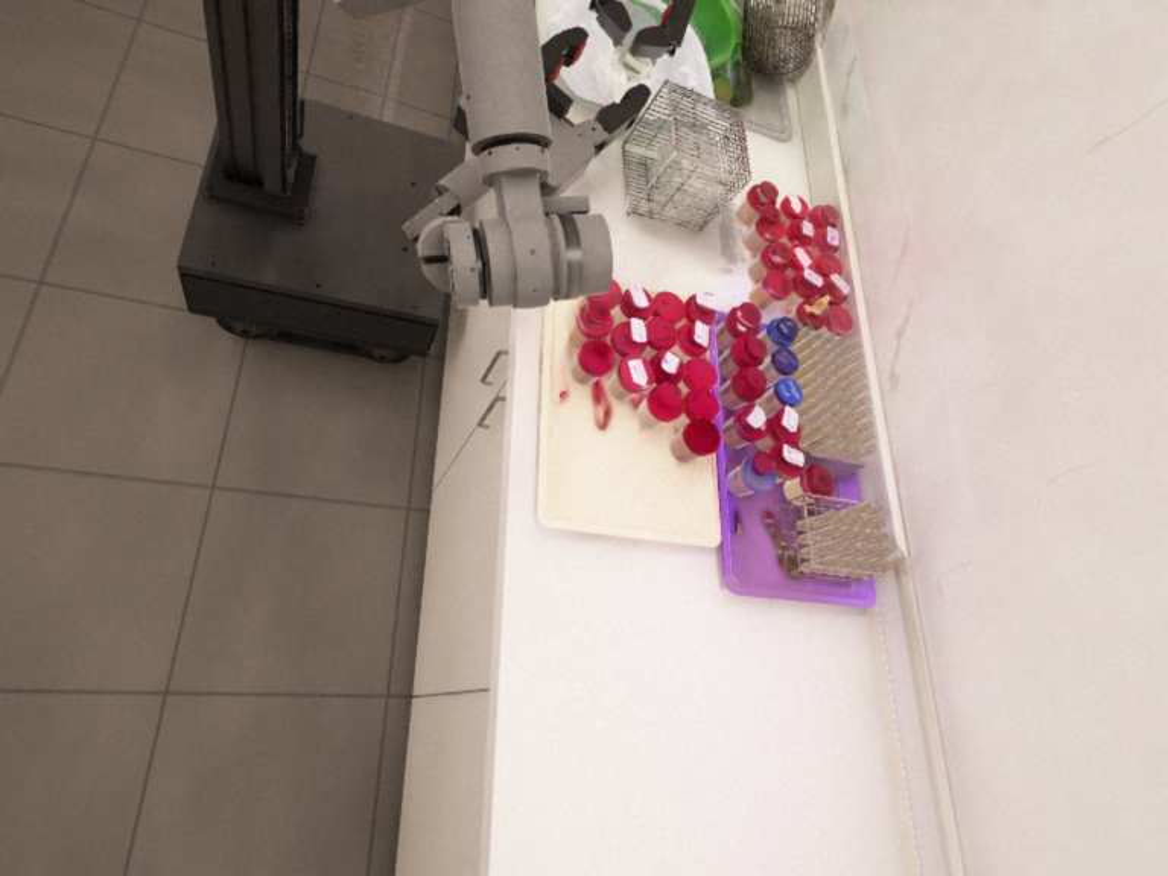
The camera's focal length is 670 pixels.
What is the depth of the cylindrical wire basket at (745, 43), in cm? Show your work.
Actual span ≈ 15.1 cm
Opposite edges: (742, 38), (817, 38)
Apparent span = 817 − 742 = 75 px
Distance = focal length × actual span / apparent span = 670 × 15.1 / 75 = 134.9 cm
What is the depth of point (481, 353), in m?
1.33
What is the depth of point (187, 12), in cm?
198.5
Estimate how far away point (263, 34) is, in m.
1.05
